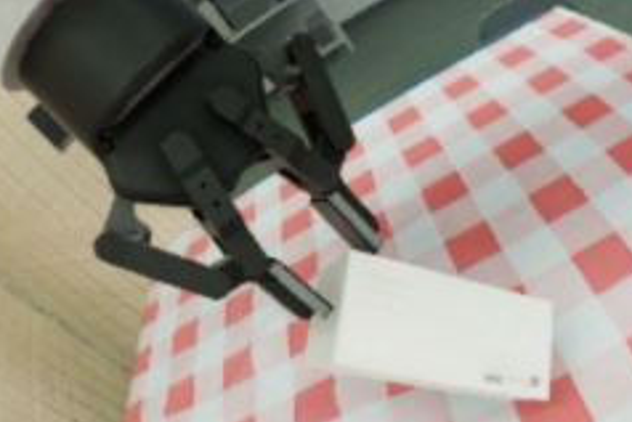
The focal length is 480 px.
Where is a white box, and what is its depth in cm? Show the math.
Location: (434, 335)
Opposite edges: (424, 387), (444, 273)
Apparent size = sqrt((444 - 424)**2 + (387 - 273)**2) = 116 px
Actual size ~ 5.7 cm
Depth = focal length * actual size / apparent size = 480 * 5.7 / 116 = 23.6 cm
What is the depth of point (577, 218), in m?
0.343
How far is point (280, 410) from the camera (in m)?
0.378
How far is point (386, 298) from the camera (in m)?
0.224
